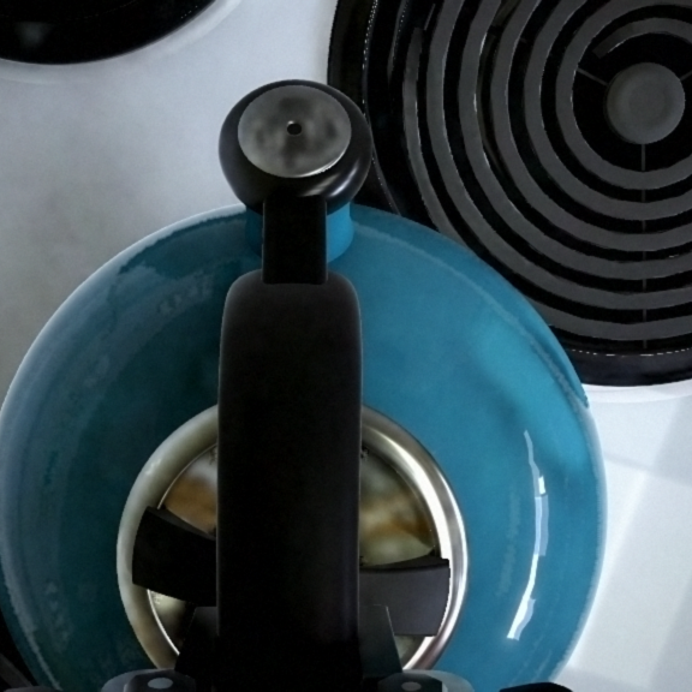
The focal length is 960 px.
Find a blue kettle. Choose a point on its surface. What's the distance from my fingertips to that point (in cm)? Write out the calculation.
Where the fingertips would meet: pixel (292, 654), depth ≈ 19.9 cm
Blue kettle: pixel (530, 478), depth ≈ 26.4 cm
Ahead = object depth − fingertip depth = 26.4 − 19.9 = 6.5 cm
Right of the fingertips ≈ 6.4 cm
Down from the fingertips ≈ -2.7 cm
Straight-line distance = √(ahead² + right² + down²) = √(6.5² + 6.4² + (-2.7)²) = 9.5 cm
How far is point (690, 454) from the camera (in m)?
0.41
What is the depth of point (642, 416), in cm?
40.4
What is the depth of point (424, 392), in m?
0.26
